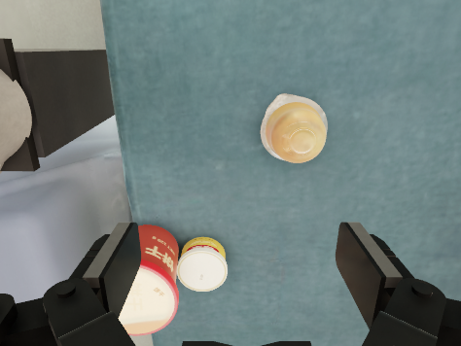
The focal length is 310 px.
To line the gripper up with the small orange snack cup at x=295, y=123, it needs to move 7.5 cm to the right.
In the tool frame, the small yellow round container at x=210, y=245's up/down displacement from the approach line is 19.6 cm down.
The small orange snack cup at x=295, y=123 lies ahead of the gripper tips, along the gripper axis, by 24.8 cm.
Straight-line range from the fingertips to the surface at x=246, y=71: 30.2 cm.
